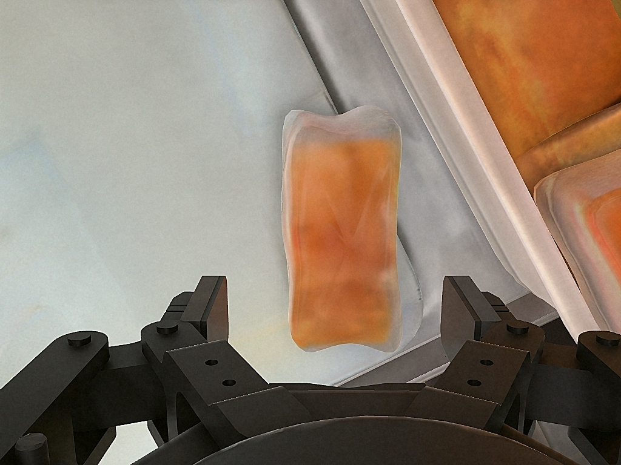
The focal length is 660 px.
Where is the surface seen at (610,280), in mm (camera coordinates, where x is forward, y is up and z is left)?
(221, -16, -100)

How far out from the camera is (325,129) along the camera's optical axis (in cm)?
23.4

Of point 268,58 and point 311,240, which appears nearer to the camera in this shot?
point 311,240

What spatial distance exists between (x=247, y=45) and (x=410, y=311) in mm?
140

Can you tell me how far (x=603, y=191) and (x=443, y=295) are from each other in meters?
0.064

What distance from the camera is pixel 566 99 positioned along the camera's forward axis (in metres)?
0.255

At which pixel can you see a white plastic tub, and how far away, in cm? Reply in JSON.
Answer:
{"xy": [499, 208], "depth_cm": 26.8}

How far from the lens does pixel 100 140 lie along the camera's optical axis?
0.939ft

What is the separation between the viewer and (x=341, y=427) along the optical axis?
6.7cm

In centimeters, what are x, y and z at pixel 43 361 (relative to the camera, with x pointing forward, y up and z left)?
(13.6, -2.7, 5.5)

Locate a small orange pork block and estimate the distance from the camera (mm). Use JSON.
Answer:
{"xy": [335, 236], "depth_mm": 244}

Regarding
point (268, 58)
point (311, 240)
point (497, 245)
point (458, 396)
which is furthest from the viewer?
point (497, 245)

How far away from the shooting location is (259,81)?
28.0 centimetres

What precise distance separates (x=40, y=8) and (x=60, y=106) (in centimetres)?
4.0

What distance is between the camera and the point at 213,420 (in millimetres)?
108

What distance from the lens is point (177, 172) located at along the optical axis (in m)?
0.290

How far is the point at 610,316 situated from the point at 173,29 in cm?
20.3

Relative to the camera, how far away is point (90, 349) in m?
0.142

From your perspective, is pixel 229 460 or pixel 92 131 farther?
pixel 92 131
